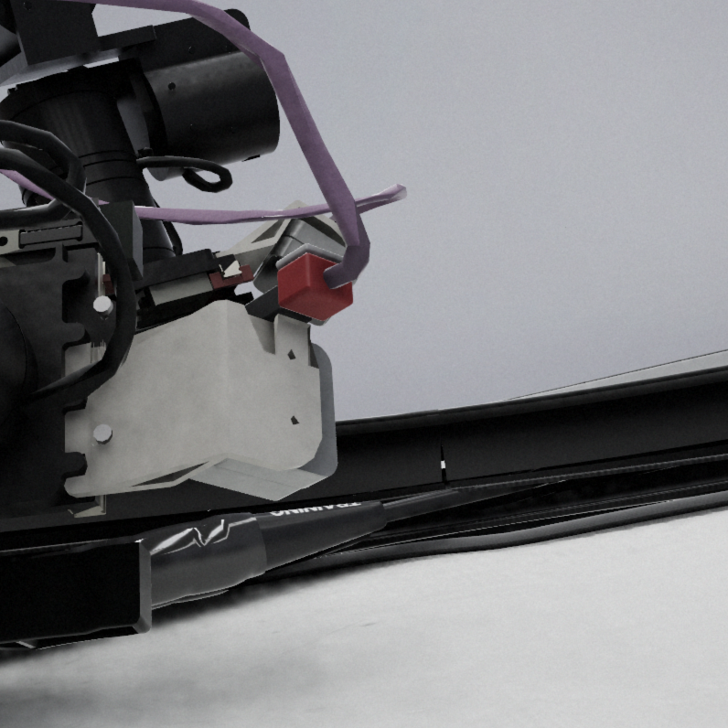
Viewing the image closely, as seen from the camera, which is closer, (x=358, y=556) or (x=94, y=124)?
(x=358, y=556)

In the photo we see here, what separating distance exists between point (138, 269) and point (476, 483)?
0.17 m

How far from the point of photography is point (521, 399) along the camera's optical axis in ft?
2.26

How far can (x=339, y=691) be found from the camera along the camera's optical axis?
0.50 meters

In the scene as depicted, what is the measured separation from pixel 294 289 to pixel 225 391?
36 millimetres

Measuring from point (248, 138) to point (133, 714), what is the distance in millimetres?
442

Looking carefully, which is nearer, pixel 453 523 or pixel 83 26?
pixel 453 523

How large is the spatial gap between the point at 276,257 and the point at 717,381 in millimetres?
253

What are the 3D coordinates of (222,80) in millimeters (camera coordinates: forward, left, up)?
(894, 67, 135)

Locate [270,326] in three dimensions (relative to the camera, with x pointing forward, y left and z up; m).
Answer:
(0.526, 0.026, 0.011)

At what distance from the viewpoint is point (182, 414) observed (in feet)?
1.66

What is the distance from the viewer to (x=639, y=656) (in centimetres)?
47.7

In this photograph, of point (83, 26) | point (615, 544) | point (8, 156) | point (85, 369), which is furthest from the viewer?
point (83, 26)

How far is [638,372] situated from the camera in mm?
861

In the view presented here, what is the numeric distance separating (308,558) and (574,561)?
112mm

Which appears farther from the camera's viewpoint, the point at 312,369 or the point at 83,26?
the point at 83,26

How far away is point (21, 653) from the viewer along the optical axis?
63.0 centimetres

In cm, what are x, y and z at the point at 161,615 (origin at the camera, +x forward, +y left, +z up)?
(65.3, 7.1, -8.8)

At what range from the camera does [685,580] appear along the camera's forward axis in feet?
1.82

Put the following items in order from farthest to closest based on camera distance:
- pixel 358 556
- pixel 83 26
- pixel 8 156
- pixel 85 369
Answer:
pixel 83 26
pixel 358 556
pixel 85 369
pixel 8 156

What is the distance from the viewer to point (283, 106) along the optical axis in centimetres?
48.7

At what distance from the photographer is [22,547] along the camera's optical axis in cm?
70.0

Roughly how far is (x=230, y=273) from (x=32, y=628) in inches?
14.08
